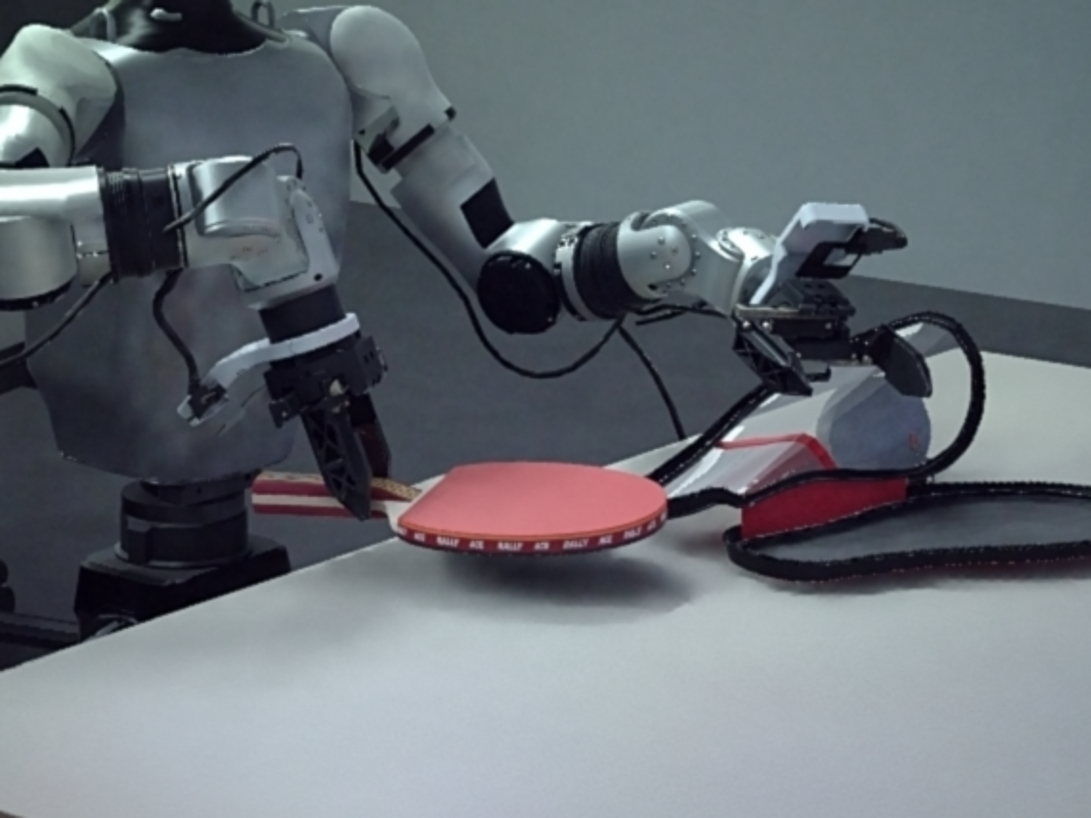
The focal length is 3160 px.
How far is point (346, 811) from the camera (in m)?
1.496
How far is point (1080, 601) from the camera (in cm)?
184.8
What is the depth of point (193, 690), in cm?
166.3
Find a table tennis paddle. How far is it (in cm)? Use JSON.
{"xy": [635, 509], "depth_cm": 184.7}
